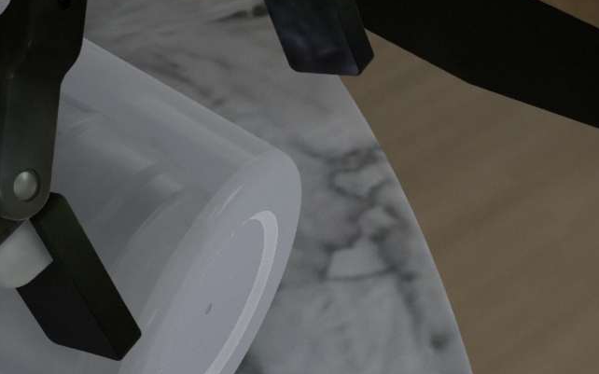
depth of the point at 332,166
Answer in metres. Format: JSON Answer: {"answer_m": 0.368}
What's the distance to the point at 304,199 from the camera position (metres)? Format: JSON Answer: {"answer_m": 0.359}
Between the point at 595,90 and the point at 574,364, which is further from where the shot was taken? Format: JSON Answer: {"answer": "point at 574,364"}
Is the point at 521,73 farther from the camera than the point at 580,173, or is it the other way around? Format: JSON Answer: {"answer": "point at 580,173"}
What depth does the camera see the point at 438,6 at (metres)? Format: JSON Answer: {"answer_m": 0.472}
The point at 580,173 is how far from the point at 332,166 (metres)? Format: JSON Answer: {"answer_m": 1.073}
